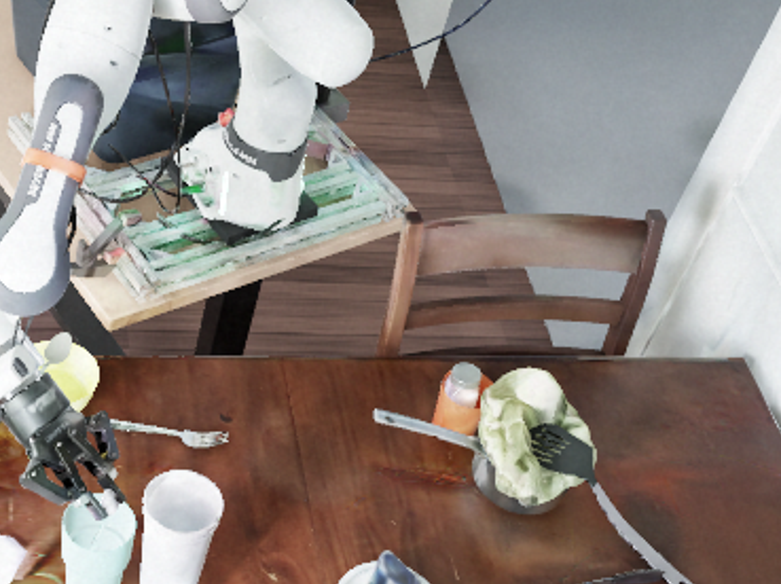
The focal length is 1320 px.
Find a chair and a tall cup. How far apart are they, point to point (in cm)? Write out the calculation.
Chair: pixel (636, 238), depth ≈ 197.3 cm
Tall cup: pixel (174, 519), depth ≈ 159.8 cm
Offset across the image ≈ 79.1 cm
Depth offset = 197.3 − 159.8 = 37.5 cm
Total distance = √(offset across the image² + depth offset²) = √(79.1² + 37.5²) = 87.5 cm
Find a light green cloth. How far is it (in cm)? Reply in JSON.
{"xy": [502, 400], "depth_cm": 180.4}
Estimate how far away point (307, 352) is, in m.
3.014
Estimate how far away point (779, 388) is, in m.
2.022
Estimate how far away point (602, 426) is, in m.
1.940
